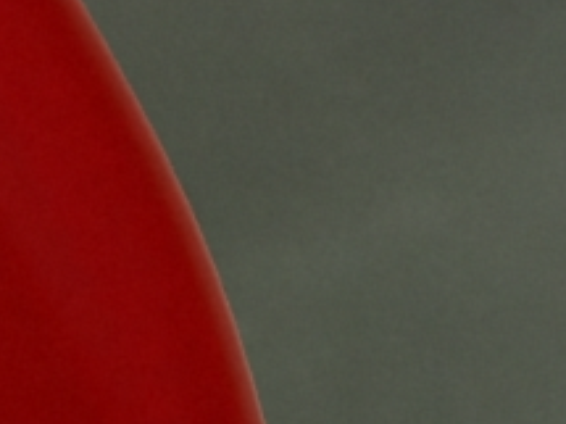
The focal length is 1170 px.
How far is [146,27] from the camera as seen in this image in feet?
0.547

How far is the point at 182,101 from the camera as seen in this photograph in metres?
0.168

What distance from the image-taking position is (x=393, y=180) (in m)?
0.174

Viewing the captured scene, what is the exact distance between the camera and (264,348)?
0.567 ft

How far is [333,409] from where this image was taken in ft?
0.574

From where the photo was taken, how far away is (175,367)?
0.052 metres

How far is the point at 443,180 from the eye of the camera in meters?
0.175

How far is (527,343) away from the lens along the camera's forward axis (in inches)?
7.02

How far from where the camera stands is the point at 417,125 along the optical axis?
0.173m
